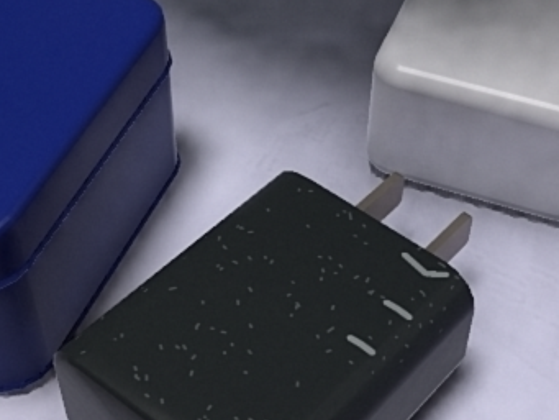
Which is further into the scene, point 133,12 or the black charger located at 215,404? point 133,12
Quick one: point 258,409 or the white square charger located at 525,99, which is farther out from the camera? the white square charger located at 525,99
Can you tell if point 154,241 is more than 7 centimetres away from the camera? yep
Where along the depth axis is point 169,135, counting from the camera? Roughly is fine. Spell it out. eighteen centimetres
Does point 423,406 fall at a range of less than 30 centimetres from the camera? yep
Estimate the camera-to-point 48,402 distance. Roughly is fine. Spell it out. fifteen centimetres
